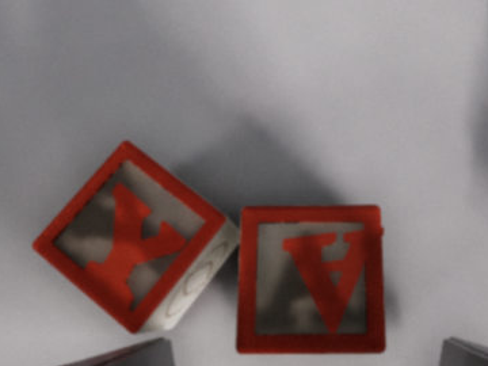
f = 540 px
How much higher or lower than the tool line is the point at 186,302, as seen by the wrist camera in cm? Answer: Up by 0.5 centimeters
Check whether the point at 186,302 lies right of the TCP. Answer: No
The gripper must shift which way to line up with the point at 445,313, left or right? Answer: Right
